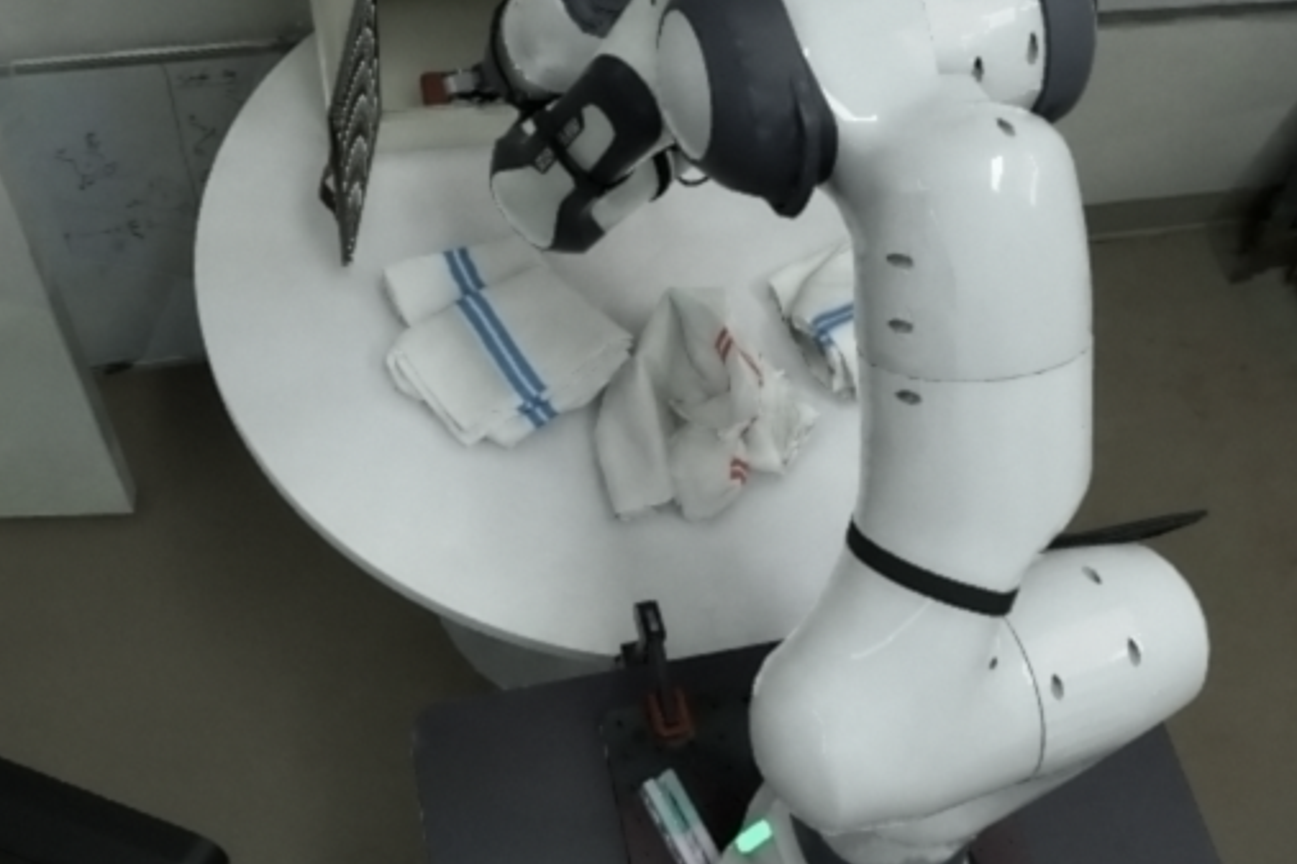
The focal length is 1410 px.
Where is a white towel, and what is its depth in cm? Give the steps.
Location: (680, 383)
Edge pixels: (604, 471), (761, 353)
Span in pixels = sqrt((761 - 604)^2 + (471 - 353)^2) = 196 px
Physical span: about 19.3 cm
Distance from the camera = focal length * physical span / span in pixels = 1410 * 19.3 / 196 = 138.8 cm
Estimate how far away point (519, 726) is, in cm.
108.8
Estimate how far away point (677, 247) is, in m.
1.470
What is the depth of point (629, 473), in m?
1.297
